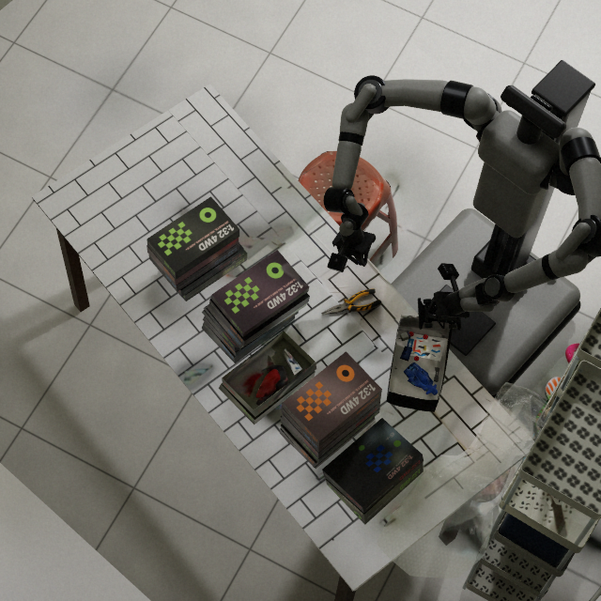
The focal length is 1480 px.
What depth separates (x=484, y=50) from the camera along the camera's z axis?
17.158 feet

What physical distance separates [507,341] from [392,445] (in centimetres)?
89.6

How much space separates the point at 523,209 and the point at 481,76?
1.37 m

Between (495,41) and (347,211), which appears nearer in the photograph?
(347,211)

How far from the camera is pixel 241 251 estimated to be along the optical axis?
4014 mm

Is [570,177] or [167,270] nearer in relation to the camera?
[570,177]

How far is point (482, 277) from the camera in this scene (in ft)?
15.13

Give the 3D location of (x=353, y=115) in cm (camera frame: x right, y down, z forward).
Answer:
(13.5, -47.0, 375.9)

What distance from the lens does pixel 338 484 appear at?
3716 millimetres

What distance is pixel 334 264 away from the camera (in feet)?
12.63

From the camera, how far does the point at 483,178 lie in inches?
155.69

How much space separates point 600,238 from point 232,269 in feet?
3.49

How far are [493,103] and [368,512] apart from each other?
1.08 m

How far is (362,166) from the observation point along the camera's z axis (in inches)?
176.56

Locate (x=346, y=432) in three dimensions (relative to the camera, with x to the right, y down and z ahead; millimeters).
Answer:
(117, 332, 3730)

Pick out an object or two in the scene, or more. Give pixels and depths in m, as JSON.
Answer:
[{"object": "clear plastic sheet", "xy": [445, 489], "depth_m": 3.766}, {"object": "dark toy box", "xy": [207, 223], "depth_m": 3.900}, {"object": "open box", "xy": [403, 392], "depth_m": 3.898}]

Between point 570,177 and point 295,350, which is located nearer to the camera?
point 570,177

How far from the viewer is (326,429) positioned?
3628mm
